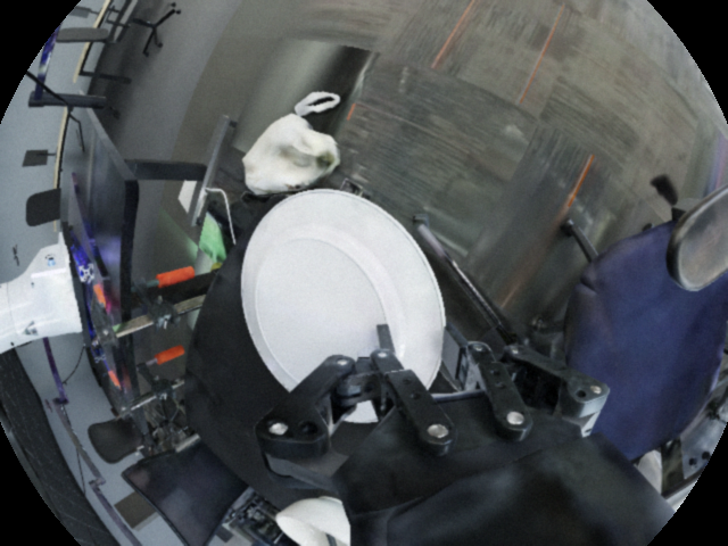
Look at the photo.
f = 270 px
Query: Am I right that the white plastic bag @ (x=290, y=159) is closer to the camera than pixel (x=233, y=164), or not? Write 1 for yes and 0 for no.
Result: 1
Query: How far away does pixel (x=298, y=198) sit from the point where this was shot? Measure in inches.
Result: 7.5 inches
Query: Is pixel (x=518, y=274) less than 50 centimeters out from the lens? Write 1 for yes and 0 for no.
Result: 0
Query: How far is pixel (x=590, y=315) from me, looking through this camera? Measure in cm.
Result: 33.3 centimeters
